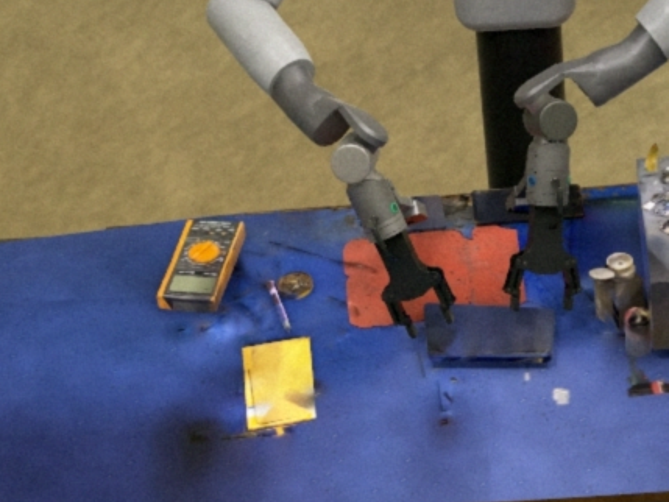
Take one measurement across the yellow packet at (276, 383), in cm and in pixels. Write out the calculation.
Physical size ≈ 9.7 cm
Opposite edges: (244, 386), (313, 380)
Size in the image = sqrt((313 - 244)^2 + (386 - 380)^2) = 69 px
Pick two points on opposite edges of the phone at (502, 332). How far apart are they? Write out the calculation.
Physical size ≈ 17.8 cm
Opposite edges: (426, 331), (553, 334)
Size in the image = sqrt((553 - 426)^2 + (334 - 331)^2) = 127 px
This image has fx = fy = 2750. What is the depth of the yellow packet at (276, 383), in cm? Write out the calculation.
Depth = focal length * physical size / size in the image = 2750 * 9.7 / 69 = 386.6 cm
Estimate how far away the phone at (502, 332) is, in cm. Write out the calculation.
Depth = focal length * physical size / size in the image = 2750 * 17.8 / 127 = 385.4 cm
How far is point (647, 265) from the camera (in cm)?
374.7
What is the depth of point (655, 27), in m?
3.703
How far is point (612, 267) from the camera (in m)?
3.785
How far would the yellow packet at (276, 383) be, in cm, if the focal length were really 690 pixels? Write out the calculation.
Depth = focal length * physical size / size in the image = 690 * 9.7 / 69 = 97.0 cm
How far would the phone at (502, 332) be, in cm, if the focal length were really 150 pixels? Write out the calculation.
Depth = focal length * physical size / size in the image = 150 * 17.8 / 127 = 21.0 cm
